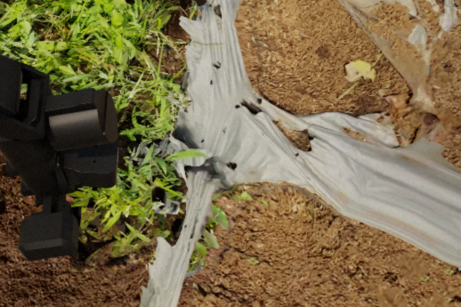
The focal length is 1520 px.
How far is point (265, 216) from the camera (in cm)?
179.3
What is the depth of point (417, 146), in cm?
180.4
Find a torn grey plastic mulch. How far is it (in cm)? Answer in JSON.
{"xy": [408, 178], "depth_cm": 177.5}
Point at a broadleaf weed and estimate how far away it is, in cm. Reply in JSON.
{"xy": [98, 257], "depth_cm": 174.6}
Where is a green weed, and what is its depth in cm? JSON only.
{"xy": [149, 170], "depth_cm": 177.8}
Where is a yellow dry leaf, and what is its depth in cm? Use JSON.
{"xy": [366, 73], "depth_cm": 187.4}
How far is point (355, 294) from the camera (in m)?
1.718
